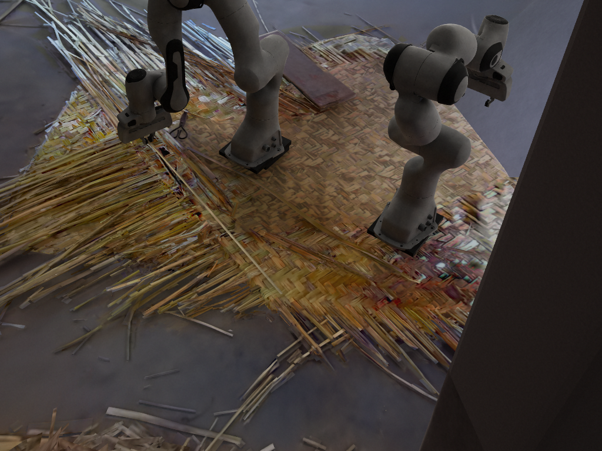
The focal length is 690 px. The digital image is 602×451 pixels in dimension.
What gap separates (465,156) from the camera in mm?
1975

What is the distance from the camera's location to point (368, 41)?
309.2 centimetres

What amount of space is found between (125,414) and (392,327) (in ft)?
2.581

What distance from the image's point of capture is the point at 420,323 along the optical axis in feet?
6.756

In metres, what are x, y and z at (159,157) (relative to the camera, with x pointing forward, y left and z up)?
(2.517, 0.514, 0.248)

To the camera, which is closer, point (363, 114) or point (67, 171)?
point (67, 171)

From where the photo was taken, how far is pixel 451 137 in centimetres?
196.7

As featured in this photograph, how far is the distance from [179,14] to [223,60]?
0.703 meters

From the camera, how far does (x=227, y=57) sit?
2.930 metres

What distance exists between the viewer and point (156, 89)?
2363 mm

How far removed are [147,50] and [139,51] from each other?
0.109 ft

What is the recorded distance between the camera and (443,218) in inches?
92.46

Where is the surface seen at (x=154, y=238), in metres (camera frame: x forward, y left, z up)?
(2.233, 0.469, -0.043)

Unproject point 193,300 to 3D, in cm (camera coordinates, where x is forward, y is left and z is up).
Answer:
(204.9, 31.8, -22.3)

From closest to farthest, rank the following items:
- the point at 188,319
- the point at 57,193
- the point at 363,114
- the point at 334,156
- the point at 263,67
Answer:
the point at 188,319, the point at 263,67, the point at 57,193, the point at 334,156, the point at 363,114

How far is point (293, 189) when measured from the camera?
7.962 ft

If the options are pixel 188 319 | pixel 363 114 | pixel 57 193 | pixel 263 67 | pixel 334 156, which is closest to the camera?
pixel 188 319

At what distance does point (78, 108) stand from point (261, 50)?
0.892m

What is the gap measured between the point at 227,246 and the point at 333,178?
489 mm

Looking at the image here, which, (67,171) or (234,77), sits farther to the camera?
(67,171)

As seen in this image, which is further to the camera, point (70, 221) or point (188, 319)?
point (70, 221)

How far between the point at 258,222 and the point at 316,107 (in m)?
0.655

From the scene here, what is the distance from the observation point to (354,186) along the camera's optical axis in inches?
96.45
